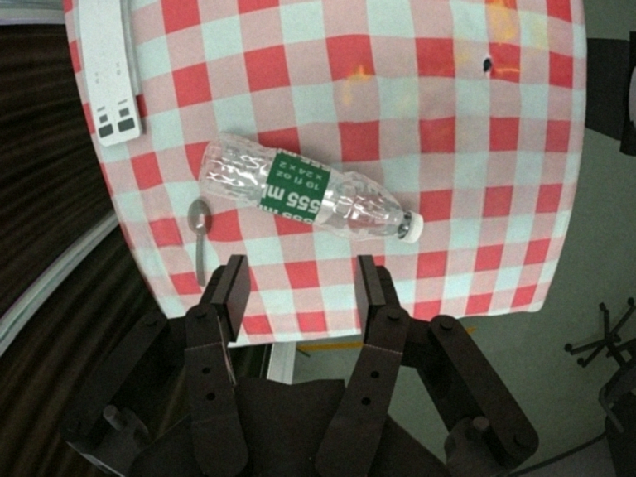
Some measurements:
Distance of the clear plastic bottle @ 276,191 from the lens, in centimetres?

26.0

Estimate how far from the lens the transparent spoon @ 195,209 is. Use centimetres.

33.2

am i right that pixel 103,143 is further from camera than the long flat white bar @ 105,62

Yep

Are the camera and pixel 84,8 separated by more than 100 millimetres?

Yep

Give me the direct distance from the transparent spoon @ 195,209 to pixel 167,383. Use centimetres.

26.2

